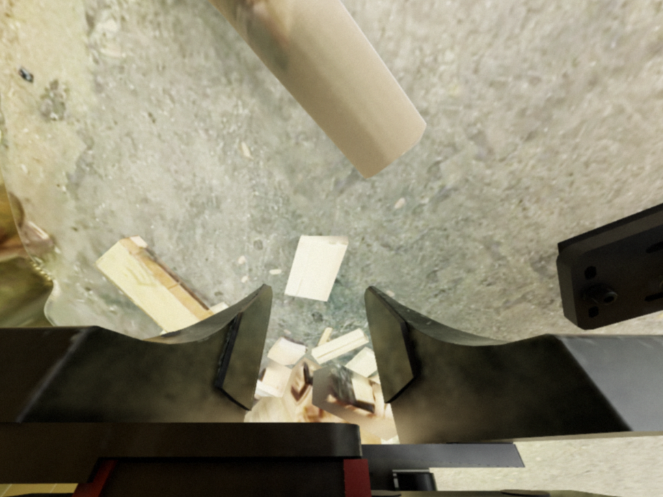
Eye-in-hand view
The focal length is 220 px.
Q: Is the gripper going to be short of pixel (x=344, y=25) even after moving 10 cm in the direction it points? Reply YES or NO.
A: NO
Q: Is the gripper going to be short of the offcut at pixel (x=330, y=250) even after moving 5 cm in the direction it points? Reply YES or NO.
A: NO
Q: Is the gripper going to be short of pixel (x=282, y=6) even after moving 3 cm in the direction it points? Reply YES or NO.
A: YES
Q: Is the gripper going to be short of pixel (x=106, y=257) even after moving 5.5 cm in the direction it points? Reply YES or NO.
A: NO
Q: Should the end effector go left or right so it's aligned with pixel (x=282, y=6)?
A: Left
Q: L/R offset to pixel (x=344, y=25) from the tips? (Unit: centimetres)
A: Right by 1.1 cm
